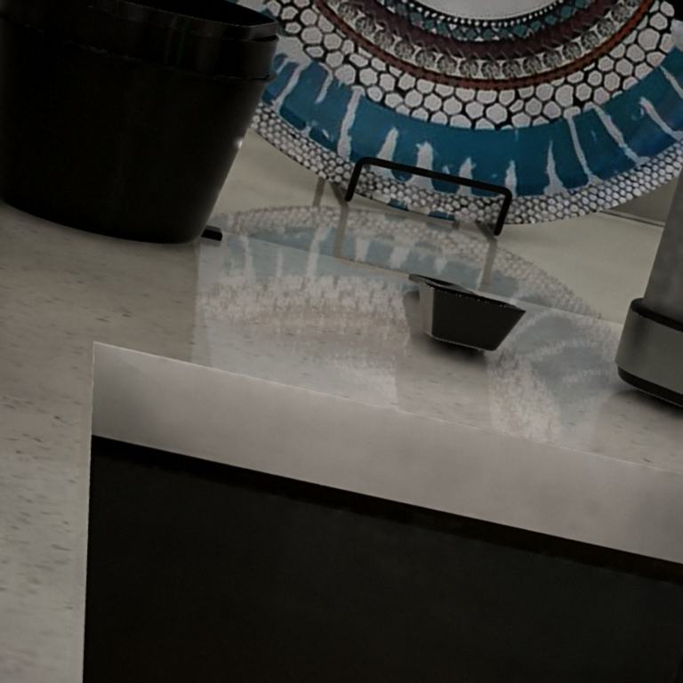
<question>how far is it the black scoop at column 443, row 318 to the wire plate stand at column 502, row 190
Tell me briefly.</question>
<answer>Estimated: 319 millimeters.</answer>
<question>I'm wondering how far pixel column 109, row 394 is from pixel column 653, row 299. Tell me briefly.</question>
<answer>Around 266 millimeters.</answer>
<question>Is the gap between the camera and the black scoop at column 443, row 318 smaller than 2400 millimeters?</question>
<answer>yes</answer>
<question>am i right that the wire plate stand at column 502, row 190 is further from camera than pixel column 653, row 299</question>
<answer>yes</answer>
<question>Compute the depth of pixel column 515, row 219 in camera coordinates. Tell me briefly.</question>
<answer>Close to 1383 millimeters.</answer>
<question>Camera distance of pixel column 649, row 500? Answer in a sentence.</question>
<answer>It's about 951 millimeters away.</answer>
